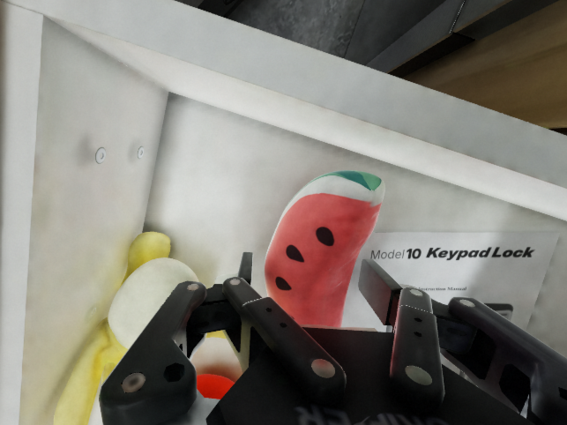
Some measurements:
**How far does the hand have to reach forward to get level with the surface at (x=540, y=252)?**
10 mm.

**How far does the hand have to reach forward to get level with the surface at (x=409, y=67)?**
202 mm.

**How far does the hand have to reach forward to get level with the surface at (x=442, y=61)?**
160 mm.

**Is the surface at (x=409, y=67) leftwards compared to the claw?**
Nope.

**Shift needed to aim at the surface at (x=540, y=252), excluding any forward motion?**
163 mm right, then 6 mm up.

**Do I correct left or right to get aligned with the surface at (x=442, y=61)?**
Right.

**My camera shows the surface at (x=442, y=61); should I move up or down in this frame to point straight at it?**
Up.

